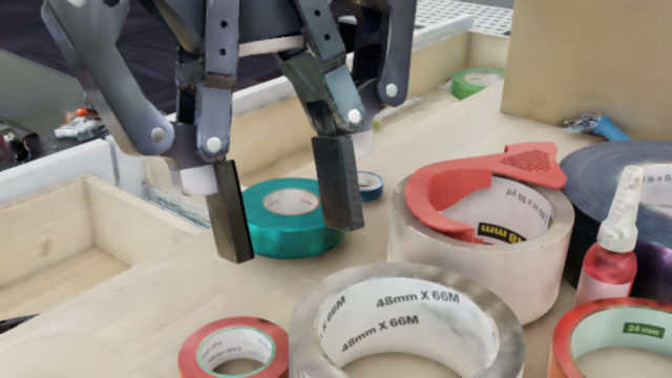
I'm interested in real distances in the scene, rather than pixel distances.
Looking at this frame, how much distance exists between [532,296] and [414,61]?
2.602 ft

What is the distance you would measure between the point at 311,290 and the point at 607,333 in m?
0.15

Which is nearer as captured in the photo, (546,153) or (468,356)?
(468,356)

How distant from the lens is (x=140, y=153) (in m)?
0.22

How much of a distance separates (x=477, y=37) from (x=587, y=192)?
2.819ft

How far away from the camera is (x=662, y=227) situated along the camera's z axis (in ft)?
1.16

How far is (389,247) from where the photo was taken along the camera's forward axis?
0.38 metres

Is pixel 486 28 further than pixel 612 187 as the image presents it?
Yes

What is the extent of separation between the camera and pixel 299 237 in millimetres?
404

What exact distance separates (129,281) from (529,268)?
223 mm

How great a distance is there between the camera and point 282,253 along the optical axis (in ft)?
1.34

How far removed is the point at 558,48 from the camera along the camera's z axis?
22.80 inches

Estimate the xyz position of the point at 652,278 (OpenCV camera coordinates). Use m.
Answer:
(0.162, 0.046, 0.345)

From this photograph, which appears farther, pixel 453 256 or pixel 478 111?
pixel 478 111

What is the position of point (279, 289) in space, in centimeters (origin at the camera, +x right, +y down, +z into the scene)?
(-3.2, 5.7, 38.4)

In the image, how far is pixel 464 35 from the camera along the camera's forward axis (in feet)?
3.91

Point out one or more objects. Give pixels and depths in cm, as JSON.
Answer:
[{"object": "glue bottle", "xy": [620, 274], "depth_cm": 33.1}, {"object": "red tape roll", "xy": [636, 315], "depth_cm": 33.2}, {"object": "blue rod", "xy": [588, 125], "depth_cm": 56.9}, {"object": "red tape dispenser", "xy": [444, 175], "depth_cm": 38.7}]

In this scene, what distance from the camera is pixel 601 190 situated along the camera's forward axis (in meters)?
0.39
